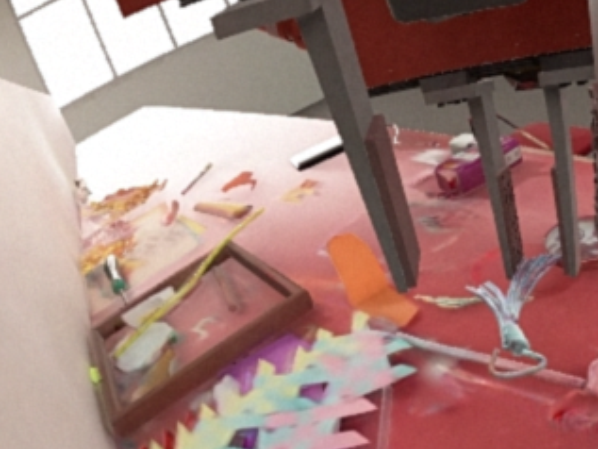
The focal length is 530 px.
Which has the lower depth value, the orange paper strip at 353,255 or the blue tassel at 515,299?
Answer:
The blue tassel
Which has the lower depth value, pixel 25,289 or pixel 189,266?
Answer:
Pixel 25,289
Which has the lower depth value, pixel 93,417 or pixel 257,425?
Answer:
Pixel 257,425
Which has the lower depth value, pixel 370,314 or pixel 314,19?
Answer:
Pixel 314,19
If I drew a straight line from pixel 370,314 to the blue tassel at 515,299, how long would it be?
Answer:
10.1 in
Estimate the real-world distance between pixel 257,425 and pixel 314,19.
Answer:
12.6 in
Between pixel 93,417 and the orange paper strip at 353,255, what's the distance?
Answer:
11.1 in
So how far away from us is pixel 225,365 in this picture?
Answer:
18.4 in
